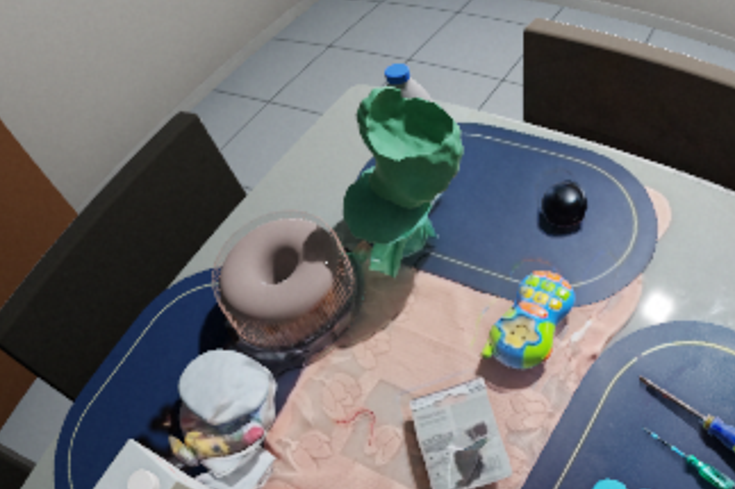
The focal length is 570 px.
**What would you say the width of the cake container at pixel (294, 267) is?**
~16.4 centimeters.

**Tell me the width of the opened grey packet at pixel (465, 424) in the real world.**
~8.6 centimeters.

